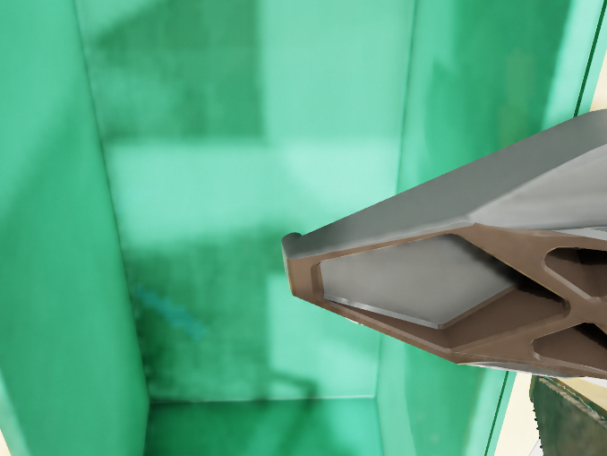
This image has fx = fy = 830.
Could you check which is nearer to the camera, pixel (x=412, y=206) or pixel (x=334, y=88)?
Pixel (x=412, y=206)

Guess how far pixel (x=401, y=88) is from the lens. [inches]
Approx. 5.9 in

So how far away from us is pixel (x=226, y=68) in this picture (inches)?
Approx. 5.7 in

